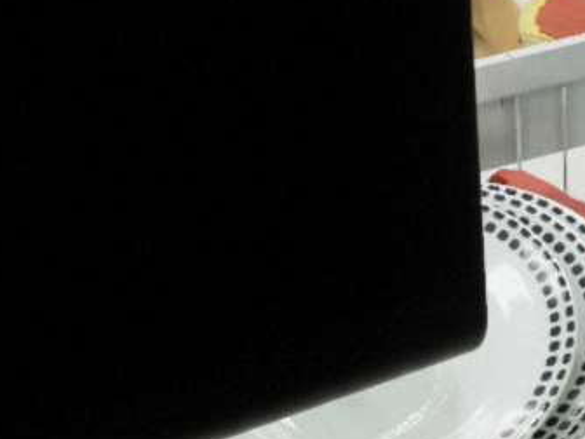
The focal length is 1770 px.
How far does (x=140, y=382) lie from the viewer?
62.8 centimetres

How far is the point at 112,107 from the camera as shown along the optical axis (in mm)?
553

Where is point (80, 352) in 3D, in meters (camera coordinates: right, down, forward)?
(-0.072, 0.046, 0.609)

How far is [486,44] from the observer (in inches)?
68.06

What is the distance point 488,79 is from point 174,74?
2.250 feet

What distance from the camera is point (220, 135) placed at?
0.574m

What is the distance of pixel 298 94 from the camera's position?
576mm

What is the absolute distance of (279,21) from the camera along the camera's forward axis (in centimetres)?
55.6

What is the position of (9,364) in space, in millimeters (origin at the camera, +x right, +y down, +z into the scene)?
(-95, 49, 601)

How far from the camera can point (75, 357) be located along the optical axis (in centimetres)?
61.0

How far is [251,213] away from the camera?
599 millimetres

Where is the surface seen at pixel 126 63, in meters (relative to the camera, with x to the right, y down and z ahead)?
(-0.051, -0.048, 0.545)

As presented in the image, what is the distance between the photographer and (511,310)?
3.538 feet
